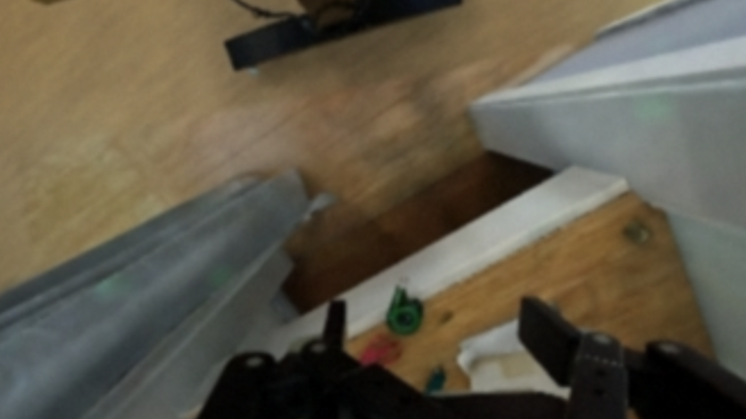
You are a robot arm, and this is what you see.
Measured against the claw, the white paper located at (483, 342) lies right.
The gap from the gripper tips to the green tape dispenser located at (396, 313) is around 0.319m.
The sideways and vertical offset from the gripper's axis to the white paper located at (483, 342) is 0.143m right and 0.190m down.
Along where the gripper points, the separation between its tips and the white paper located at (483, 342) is 0.292m.
